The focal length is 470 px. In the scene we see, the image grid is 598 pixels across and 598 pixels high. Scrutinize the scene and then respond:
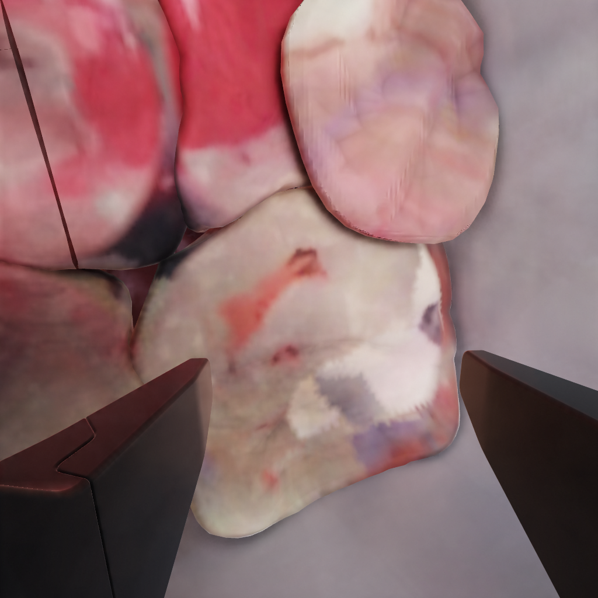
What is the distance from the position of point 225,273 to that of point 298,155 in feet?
0.206

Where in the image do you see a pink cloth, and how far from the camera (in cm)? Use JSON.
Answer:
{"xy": [412, 73], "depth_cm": 19.2}

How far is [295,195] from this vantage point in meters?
0.213

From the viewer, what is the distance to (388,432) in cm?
24.3

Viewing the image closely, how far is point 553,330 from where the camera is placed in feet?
0.688

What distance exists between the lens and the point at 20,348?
0.180m

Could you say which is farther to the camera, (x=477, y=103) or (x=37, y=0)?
(x=477, y=103)

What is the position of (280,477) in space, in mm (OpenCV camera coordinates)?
(-9, 83, 219)

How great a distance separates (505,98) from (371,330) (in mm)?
120

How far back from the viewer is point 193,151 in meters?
0.192

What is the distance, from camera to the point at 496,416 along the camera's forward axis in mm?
89

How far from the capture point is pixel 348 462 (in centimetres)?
23.1

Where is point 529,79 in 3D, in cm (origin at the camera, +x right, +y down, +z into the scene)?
(9.4, -8.9, 19.0)

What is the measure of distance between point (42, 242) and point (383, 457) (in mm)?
180

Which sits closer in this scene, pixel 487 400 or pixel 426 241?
pixel 487 400

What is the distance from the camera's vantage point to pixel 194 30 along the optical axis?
185 mm

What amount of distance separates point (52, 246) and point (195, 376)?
0.398 ft

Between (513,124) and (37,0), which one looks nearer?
(37,0)
